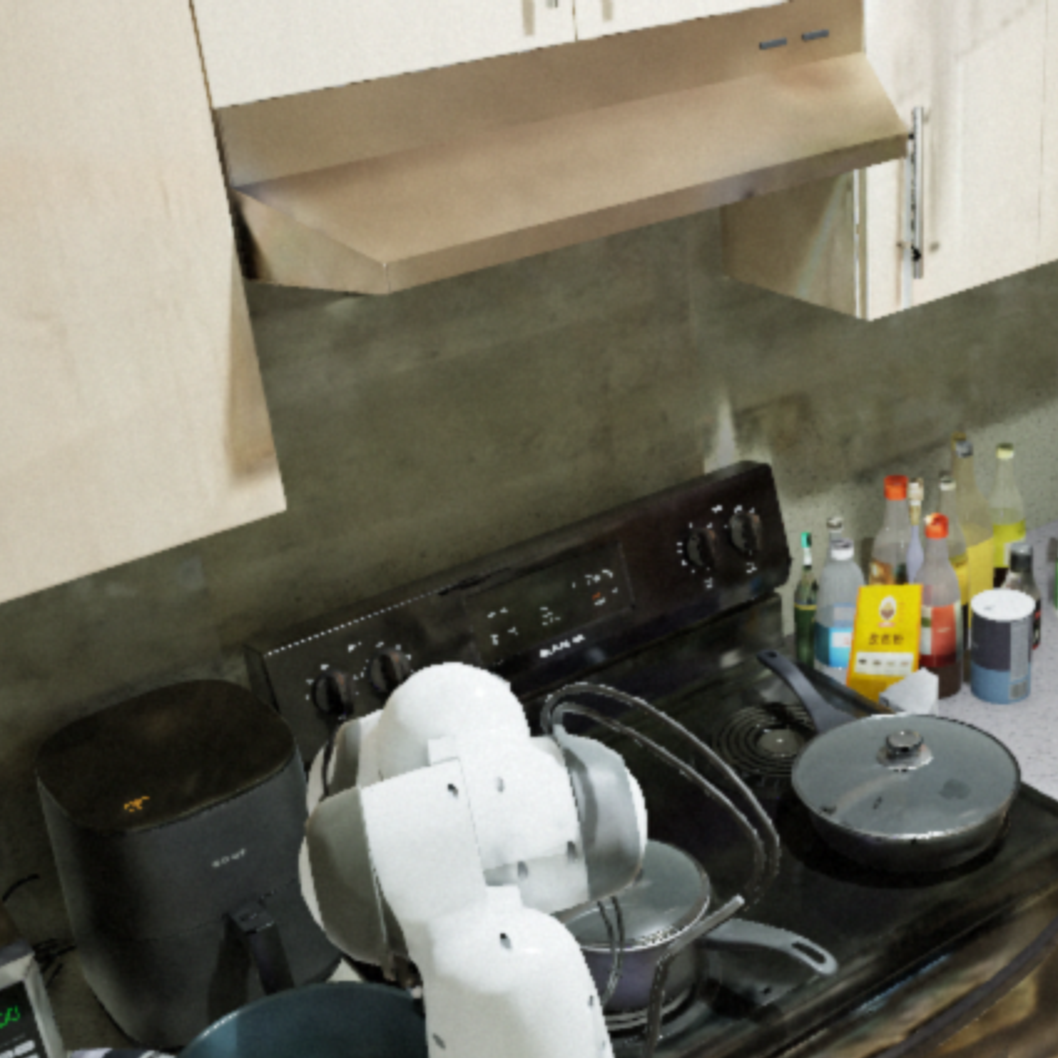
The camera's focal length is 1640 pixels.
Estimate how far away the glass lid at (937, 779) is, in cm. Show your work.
Physical span ≈ 26.8 cm
Edges: (792, 767), (1020, 787)
Span in pixels = √((1020 - 792)² + (787 - 767)²) = 229 px
Distance = focal length × physical span / span in pixels = 1640 × 26.8 / 229 = 191.9 cm
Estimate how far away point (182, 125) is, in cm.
142.4
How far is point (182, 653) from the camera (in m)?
1.927
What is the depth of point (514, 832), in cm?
99.7
